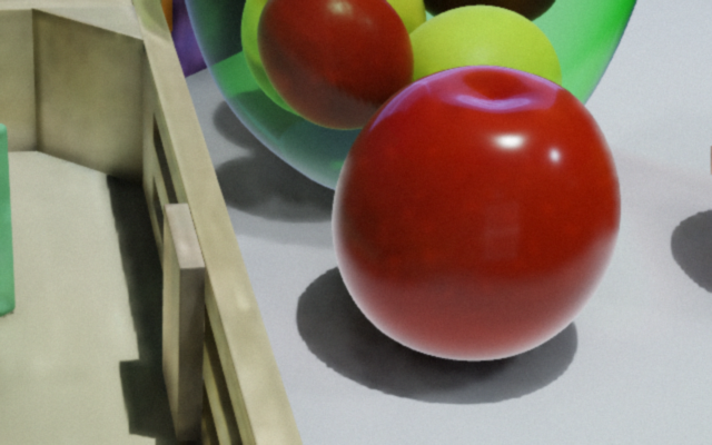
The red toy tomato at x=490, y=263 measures 2.9 inches across.
